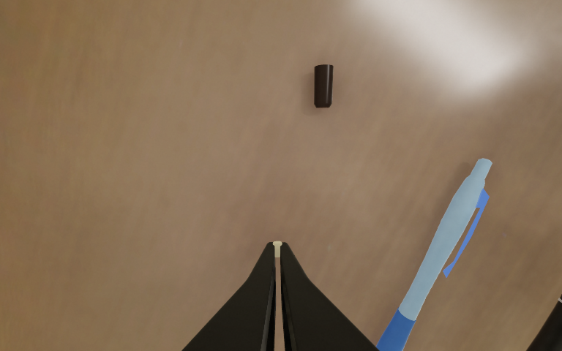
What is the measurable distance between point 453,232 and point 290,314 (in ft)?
0.320

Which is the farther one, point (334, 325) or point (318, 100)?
point (318, 100)

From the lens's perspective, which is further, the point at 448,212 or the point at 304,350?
the point at 448,212

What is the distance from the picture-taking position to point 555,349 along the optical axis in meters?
0.118

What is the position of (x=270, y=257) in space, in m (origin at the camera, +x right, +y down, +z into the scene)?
(-0.004, 0.031, 0.090)

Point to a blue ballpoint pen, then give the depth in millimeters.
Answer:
(462, 213), 113 millimeters

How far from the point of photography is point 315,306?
0.061 m

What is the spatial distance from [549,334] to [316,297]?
0.472 feet

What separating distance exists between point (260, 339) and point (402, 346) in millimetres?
114

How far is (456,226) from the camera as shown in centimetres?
11.3

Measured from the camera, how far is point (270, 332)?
87 millimetres

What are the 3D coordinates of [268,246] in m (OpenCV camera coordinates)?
(-0.005, 0.030, 0.101)

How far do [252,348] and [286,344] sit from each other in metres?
0.045

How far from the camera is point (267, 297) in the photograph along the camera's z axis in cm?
6.5

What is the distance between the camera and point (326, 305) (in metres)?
0.061

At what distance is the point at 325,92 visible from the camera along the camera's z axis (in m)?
0.101

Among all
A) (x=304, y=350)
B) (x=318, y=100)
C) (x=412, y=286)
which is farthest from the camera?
(x=412, y=286)

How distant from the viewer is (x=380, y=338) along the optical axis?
13.3 cm
